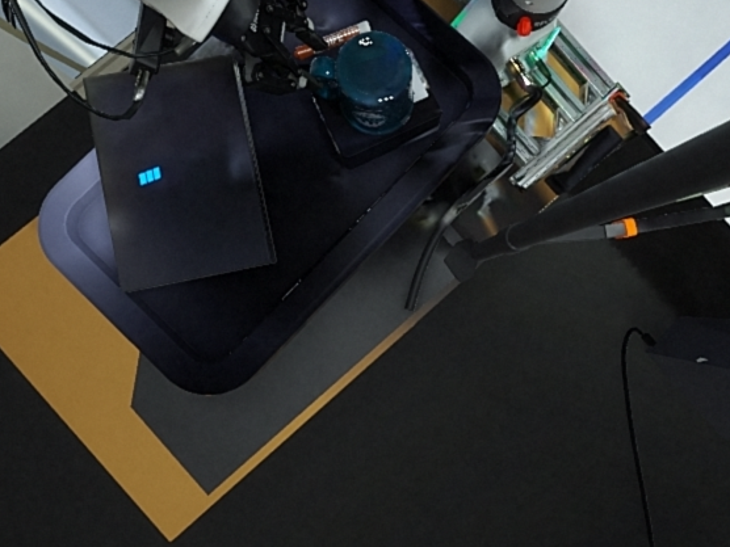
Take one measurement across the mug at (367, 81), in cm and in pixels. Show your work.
Physical size ≈ 13.1 cm
Edges: (345, 42), (396, 131)
Apparent size = sqrt((396 - 345)^2 + (131 - 42)^2) = 103 px
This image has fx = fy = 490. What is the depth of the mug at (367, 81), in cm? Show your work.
Depth = focal length * physical size / apparent size = 490 * 13.1 / 103 = 62.3 cm
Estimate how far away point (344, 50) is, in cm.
59.9
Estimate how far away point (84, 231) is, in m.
0.72
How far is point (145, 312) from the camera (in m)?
0.69
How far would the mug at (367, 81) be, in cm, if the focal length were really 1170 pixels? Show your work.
Depth = focal length * physical size / apparent size = 1170 * 13.1 / 103 = 148.8 cm
